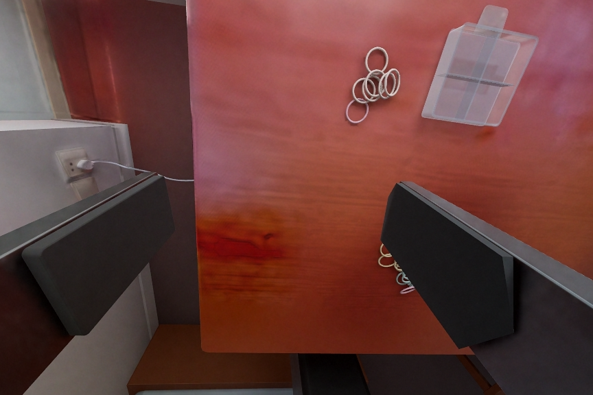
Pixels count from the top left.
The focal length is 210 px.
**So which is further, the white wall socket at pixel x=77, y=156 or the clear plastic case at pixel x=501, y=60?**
The white wall socket is further away.

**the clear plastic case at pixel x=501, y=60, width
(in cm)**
I'd put it at 7.1 centimeters.

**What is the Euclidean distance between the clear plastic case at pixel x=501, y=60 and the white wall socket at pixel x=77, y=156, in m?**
Straight line: 0.916 meters.

